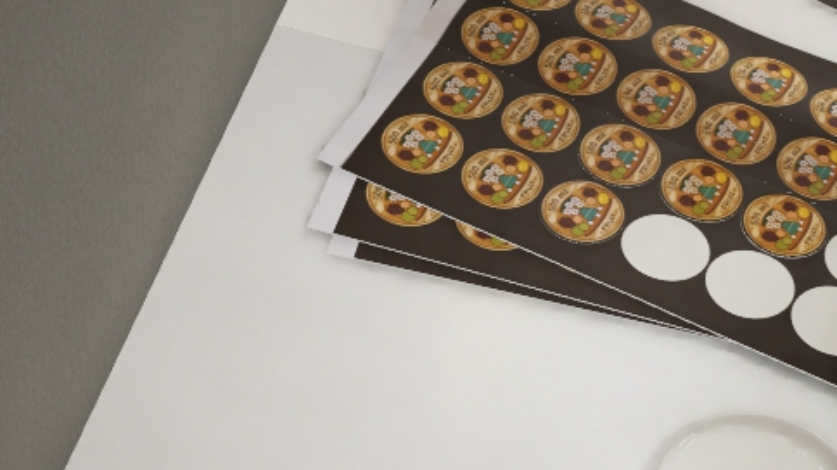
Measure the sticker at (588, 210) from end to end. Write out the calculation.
Real size ~ 6.2 cm
Edge pixels: (539, 210), (625, 210)
Size in the image = 625 - 539 = 86 px
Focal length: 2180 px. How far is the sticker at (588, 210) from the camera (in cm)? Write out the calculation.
Distance from the camera = focal length * real size / size in the image = 2180 * 6.2 / 86 = 157.2 cm
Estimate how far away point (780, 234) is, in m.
1.57
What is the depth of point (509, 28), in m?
1.67
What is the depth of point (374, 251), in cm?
152.6
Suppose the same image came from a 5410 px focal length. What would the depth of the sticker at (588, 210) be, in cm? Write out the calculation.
Distance from the camera = focal length * real size / size in the image = 5410 * 6.2 / 86 = 390.0 cm
